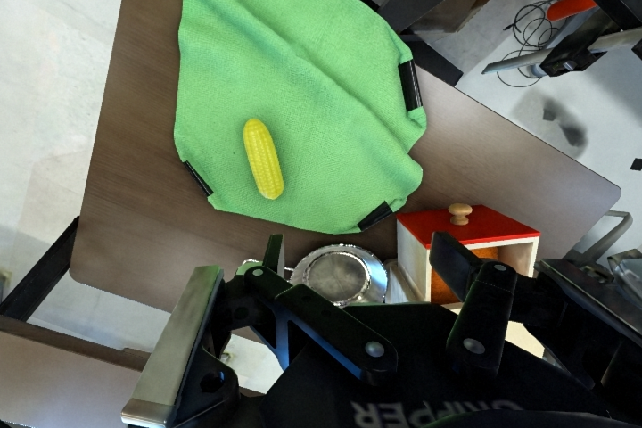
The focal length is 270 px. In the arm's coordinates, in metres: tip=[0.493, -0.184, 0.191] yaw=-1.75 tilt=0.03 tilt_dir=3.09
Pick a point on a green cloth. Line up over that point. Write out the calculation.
Green cloth: at (365, 126)
Going straight down, the gripper lands at: (327, 169)
Error right in the picture: about 0.041 m
Error up in the picture: about 0.051 m
Picture right, in the arm's axes = (cos(yaw), sin(yaw)) = (cos(-1.75), sin(-1.75)) = (-0.178, -0.984)
Picture up, in the arm's axes = (-sin(yaw), cos(yaw)) = (0.984, -0.178)
Move = error right * picture right + error up * picture up = 0.041 * (-0.178, -0.984) + 0.051 * (0.984, -0.178) = (0.043, -0.049) m
Target = tip + move = (0.493, -0.184) + (0.043, -0.049) = (0.536, -0.233) m
Length of the move = sqrt(0.043^2 + (-0.049)^2) = 0.065 m
Lined up before moving (within 0.02 m)? 0.065 >= 0.02, so no
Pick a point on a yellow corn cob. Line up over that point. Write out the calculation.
Yellow corn cob: at (258, 131)
Going straight down, the gripper lands at: (327, 169)
Error right in the picture: about -0.077 m
Error up in the picture: about 0.049 m
Picture right, in the arm's axes = (cos(yaw), sin(yaw)) = (cos(-1.75), sin(-1.75)) = (-0.178, -0.984)
Picture up, in the arm's axes = (-sin(yaw), cos(yaw)) = (0.984, -0.178)
Move = error right * picture right + error up * picture up = -0.077 * (-0.178, -0.984) + 0.049 * (0.984, -0.178) = (0.062, 0.067) m
Target = tip + move = (0.493, -0.184) + (0.062, 0.067) = (0.555, -0.117) m
Length of the move = sqrt(0.062^2 + 0.067^2) = 0.091 m
Lined up before moving (within 0.02 m)? 0.091 >= 0.02, so no
